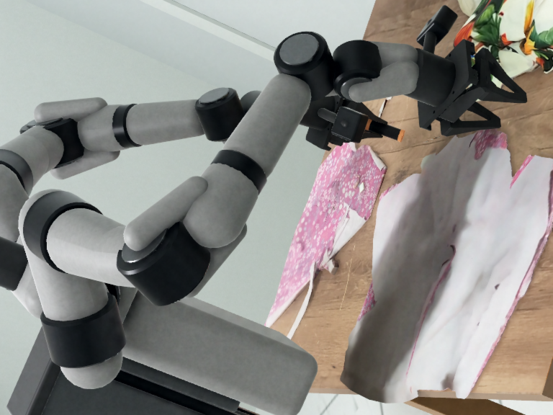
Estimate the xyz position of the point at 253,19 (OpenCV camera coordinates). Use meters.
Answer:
(-0.052, -0.431, 4.368)

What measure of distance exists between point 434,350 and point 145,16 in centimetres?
229.8

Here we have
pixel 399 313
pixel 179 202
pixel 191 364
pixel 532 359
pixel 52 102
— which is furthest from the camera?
pixel 52 102

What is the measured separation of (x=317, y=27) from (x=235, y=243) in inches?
86.54

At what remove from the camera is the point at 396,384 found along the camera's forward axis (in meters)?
2.570

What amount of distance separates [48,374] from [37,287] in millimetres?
174

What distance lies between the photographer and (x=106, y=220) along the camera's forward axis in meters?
2.192

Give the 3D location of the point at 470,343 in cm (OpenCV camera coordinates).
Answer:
(24.6, 17.2, 241.9)

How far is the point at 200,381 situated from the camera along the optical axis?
2495mm

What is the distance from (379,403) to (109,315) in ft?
7.098

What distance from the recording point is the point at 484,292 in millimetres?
2439

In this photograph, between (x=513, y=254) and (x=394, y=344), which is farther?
(x=394, y=344)

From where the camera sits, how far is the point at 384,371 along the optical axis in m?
2.616

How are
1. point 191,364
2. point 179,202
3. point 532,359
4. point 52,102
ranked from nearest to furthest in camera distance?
point 179,202, point 532,359, point 191,364, point 52,102

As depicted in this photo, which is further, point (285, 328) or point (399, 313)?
point (285, 328)

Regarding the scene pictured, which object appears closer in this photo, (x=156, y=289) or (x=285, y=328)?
(x=156, y=289)

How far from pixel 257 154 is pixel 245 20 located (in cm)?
232.0

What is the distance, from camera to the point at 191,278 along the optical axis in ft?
6.818

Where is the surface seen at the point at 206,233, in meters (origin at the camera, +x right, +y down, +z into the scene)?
(-0.076, 0.029, 2.074)

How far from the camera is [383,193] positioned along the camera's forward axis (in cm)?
285.4

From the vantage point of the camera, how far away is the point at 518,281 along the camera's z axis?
237.7cm

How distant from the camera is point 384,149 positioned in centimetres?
292.1

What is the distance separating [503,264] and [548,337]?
0.583 feet
